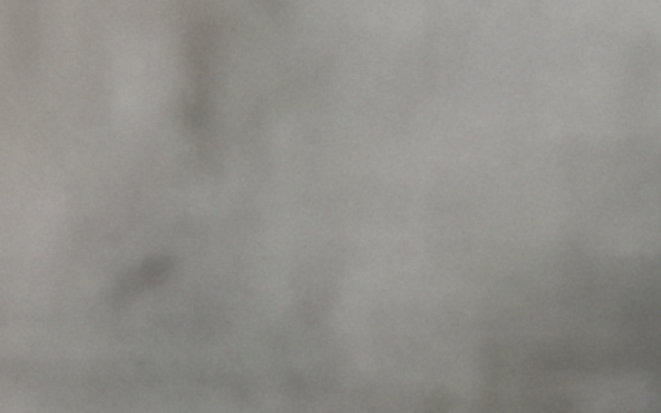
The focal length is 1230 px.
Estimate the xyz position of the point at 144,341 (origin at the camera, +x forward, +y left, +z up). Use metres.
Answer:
(0.071, 0.011, -0.008)

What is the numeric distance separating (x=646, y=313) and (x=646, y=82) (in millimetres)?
14

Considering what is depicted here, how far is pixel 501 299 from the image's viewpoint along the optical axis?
0.224 ft

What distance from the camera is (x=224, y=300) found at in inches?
2.73

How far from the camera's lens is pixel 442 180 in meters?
0.07

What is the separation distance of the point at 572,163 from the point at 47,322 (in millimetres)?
31

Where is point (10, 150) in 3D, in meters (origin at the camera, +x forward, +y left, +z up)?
(0.065, 0.017, 0.003)

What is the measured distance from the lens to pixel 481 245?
67 mm

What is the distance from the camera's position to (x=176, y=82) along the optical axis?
2.48 inches

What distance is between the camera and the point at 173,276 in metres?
0.07

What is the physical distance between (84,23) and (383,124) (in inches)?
0.63

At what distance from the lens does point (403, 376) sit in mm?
71

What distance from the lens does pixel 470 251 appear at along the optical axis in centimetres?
6.7

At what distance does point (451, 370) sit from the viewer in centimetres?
7.1

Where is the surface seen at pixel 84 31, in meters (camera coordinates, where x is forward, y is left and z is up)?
(0.062, 0.012, 0.009)
